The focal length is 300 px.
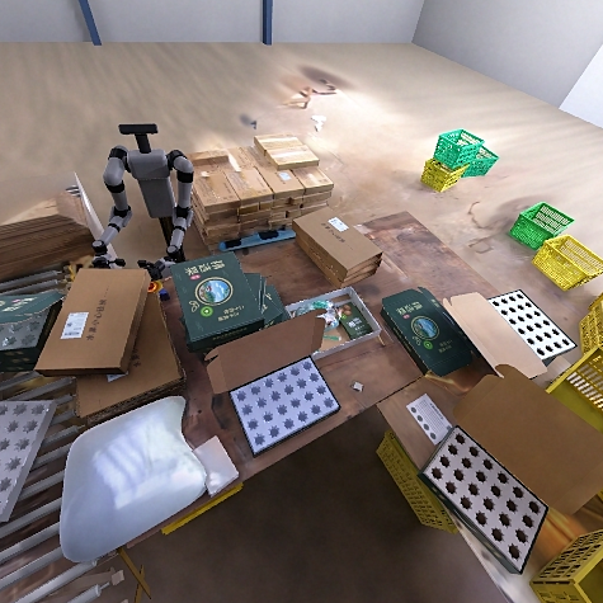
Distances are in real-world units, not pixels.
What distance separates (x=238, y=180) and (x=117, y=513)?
2586 mm

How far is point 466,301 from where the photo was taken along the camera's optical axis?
5.912 feet

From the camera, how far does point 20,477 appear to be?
118.6cm

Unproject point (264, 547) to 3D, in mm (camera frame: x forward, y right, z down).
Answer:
(1708, -202, 1364)

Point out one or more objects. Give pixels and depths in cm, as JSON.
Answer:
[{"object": "brown shipping carton", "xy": [94, 314], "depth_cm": 139.4}, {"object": "roller conveyor", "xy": [56, 587], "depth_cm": 104.7}, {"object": "open gift box", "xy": [505, 417], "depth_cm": 135.5}, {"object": "open fruit box", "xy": [488, 329], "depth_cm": 168.6}]

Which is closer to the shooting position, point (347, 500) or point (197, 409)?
point (197, 409)

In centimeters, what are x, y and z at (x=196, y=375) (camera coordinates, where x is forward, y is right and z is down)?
(151.6, -51.9, 36.2)

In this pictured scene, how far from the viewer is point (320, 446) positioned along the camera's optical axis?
2059 mm

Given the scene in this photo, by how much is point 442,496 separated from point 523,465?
39.2cm

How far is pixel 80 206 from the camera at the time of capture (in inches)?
74.82

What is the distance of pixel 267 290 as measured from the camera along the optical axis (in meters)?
1.811

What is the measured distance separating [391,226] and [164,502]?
7.349 feet

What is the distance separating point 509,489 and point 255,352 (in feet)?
4.014

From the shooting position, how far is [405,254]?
7.370 ft

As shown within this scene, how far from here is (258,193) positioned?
2.761 meters

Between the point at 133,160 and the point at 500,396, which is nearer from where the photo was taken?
the point at 500,396

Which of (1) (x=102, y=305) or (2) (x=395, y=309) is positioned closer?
(1) (x=102, y=305)

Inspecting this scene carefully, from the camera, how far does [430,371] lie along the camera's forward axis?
5.403 feet
